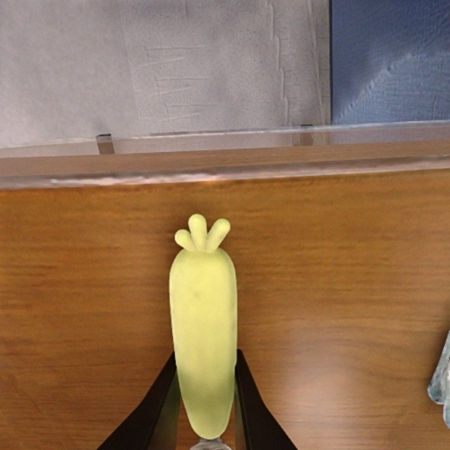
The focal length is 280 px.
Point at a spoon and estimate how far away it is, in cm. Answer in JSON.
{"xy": [198, 359], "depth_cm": 8.7}
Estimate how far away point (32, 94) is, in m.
0.705
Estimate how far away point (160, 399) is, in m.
0.081
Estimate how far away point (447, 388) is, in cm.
12.2
